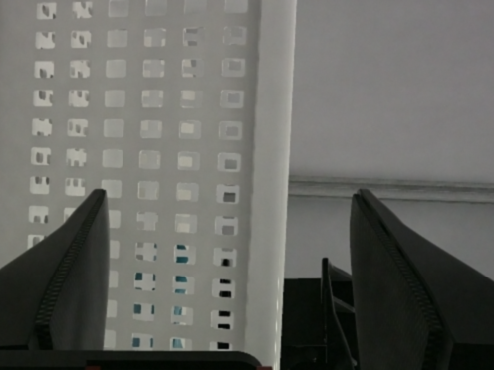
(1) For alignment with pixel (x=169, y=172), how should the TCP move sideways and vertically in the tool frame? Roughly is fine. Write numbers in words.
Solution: two centimetres to the left and zero centimetres up
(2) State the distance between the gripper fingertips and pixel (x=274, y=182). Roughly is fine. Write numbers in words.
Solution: four centimetres
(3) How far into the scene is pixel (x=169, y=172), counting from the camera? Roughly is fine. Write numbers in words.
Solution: twenty-six centimetres
